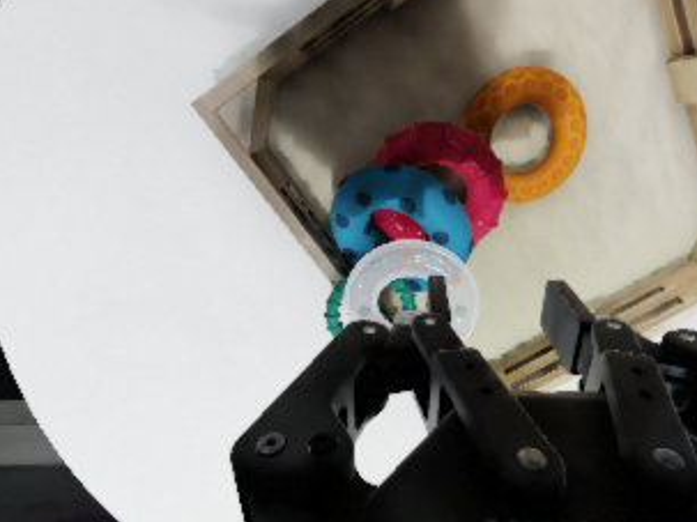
depth from camera for the blue ring located at 366,180
A: 16.9 cm
B: 24.0 cm
C: 34.0 cm
D: 11.9 cm
Answer: B
Compute the depth of the red ring located at 488,185 in camera coordinates.
A: 8.9 cm
B: 24.6 cm
C: 14.8 cm
Answer: B
How far is the orange ring located at 477,116 from me, looking through this camera?
A: 25.9 cm
B: 13.3 cm
C: 50.6 cm
Answer: A
How far is the spot at pixel 548,263 from where the picture was taken?
A: 21.5 cm
B: 31.2 cm
Answer: B
Depth comparison between the spot at pixel 479,504 and the spot at pixel 599,95: which is farther?
A: the spot at pixel 479,504
B: the spot at pixel 599,95
Answer: B
Find the depth of the spot at pixel 484,70.
A: 58.1 cm
B: 125.1 cm
C: 27.0 cm
Answer: C
The spot at pixel 610,511 and the spot at pixel 539,364: which of them is farther from the lens?
A: the spot at pixel 610,511
B: the spot at pixel 539,364
Answer: B
What depth would a depth sensor at the camera report for the spot at pixel 383,70?
A: 46.3 cm
B: 78.2 cm
C: 27.5 cm
D: 132.0 cm
Answer: C
